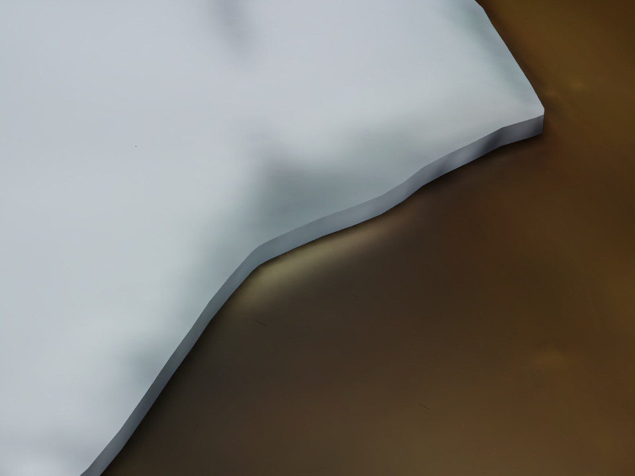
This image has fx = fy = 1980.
- The spot at pixel (155,62) and the spot at pixel (546,348): which is further from the camera?
- Out of the spot at pixel (155,62) and the spot at pixel (546,348), the one further from the camera is the spot at pixel (155,62).
- Depth to the spot at pixel (49,345), please.
- The distance from the camera to the spot at pixel (49,345) is 656 mm.
- Is the spot at pixel (427,352) more than 400 mm from where the picture was taken? Return a boolean.
- true
